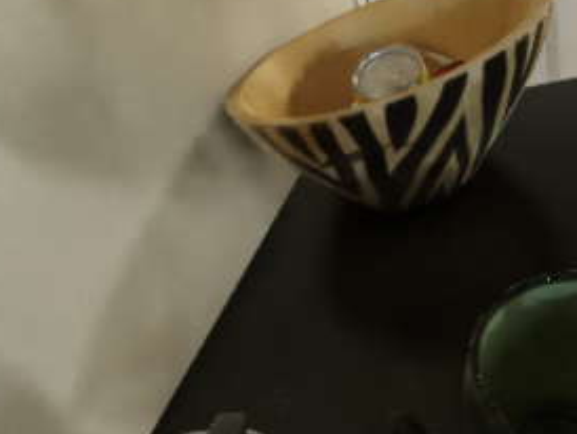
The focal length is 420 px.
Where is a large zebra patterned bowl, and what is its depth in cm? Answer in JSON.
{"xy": [466, 22], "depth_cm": 46.5}
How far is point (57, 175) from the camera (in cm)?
28.3
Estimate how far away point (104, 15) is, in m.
0.32
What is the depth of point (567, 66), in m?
1.16
